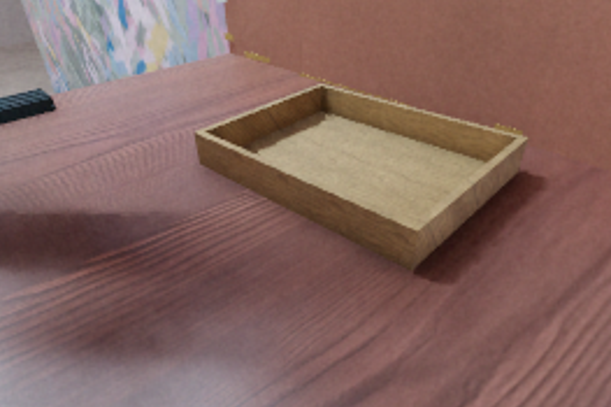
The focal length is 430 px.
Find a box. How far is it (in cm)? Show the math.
Position in the image: (389, 182)
Opposite edges: (195, 131), (480, 206)
Size in the image = sqrt((480 - 195)^2 + (206 - 131)^2) = 295 px
Real size: about 29.7 cm
Depth = focal length * real size / size in the image = 430 * 29.7 / 295 = 43.3 cm
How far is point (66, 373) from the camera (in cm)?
27.2
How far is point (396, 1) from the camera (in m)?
0.562
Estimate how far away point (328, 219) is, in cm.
37.8
